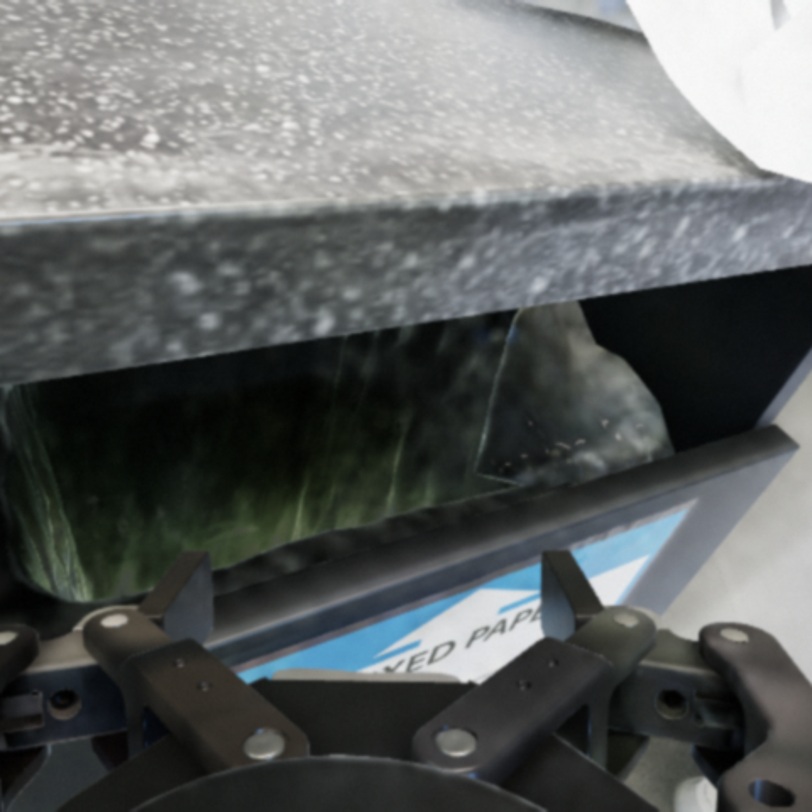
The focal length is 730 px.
How much should the claw move across and up or down to aim at the surface at (100, 21)? I need it in cm.
Answer: Left by 6.8 cm and up by 14.1 cm.
Tell me if the surface at (574, 320) is further right than the fingers.
Answer: Yes.
Estimate the vertical offset, in the gripper frame, from the end-effector axis to the surface at (252, 677). I need it in cm.
Answer: Down by 7.4 cm.
Relative to the claw's center line in the wrist camera, how far up or down is the surface at (574, 320)? I need it in cm.
Answer: Up by 4.9 cm.
Identify whether the surface at (252, 677) is left or right of the gripper in the image.
Answer: Left.
how far do the fingers have to go forward to get to the surface at (252, 677)
I need it in cm.
Answer: 6.8 cm.
